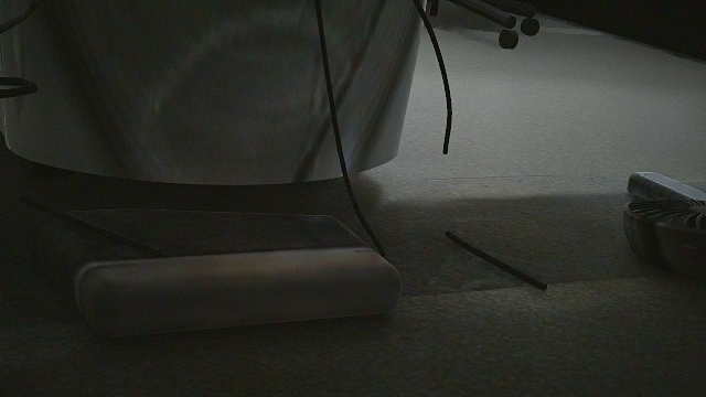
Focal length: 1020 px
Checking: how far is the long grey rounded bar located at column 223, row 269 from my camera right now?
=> 97.0 cm
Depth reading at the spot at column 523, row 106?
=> 215.1 cm
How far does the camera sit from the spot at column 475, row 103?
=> 212.7 cm
